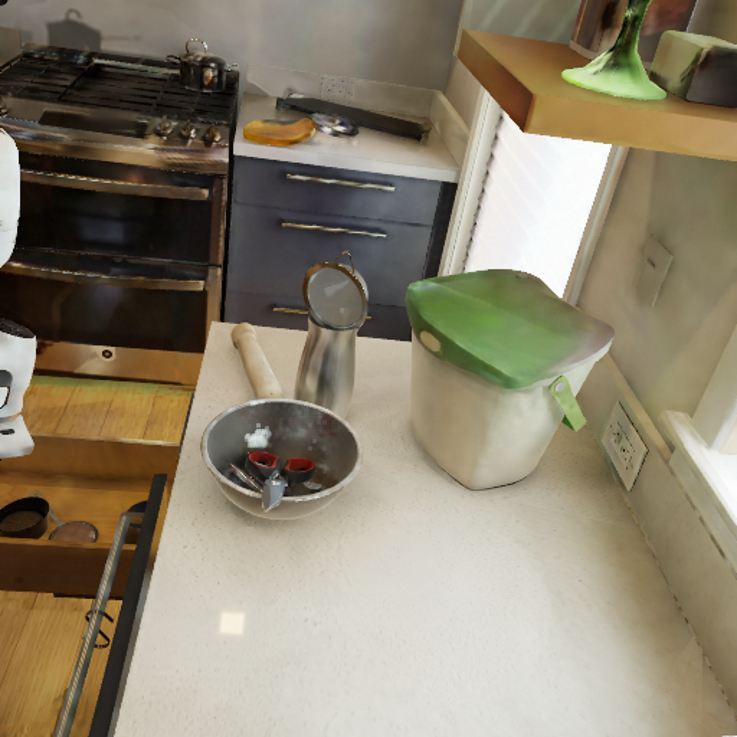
the red handled utensil at pixel (269, 474) to the oven door at pixel (166, 223) straight line ... 1.6 meters
sensor-to-pot at pixel (206, 68) distance ... 2.4 meters
depth order the drawer at pixel (300, 195) vs the strainer at pixel (323, 288) - farther ... the drawer
distant one of the oven door at pixel (166, 223), the white bin at pixel (513, 369) ... the oven door
